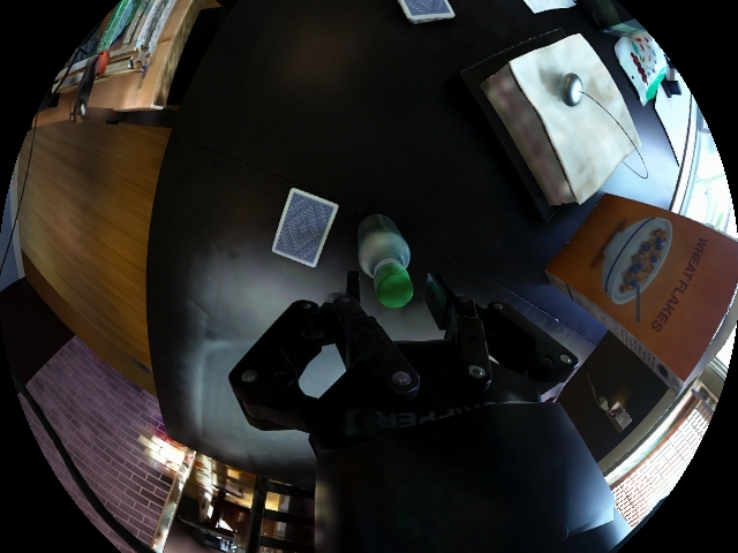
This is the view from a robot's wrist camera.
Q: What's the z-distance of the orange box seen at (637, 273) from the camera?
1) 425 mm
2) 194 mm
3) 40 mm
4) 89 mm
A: 2)
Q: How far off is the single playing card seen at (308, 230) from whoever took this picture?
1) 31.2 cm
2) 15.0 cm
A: 1)
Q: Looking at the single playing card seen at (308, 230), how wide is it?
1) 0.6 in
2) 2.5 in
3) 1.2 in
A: 2)
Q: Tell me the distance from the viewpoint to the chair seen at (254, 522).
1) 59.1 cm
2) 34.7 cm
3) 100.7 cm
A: 1)
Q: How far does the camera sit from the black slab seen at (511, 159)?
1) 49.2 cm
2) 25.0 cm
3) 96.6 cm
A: 2)
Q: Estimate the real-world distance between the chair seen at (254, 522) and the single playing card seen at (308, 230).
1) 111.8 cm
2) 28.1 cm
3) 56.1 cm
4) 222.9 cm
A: 1)
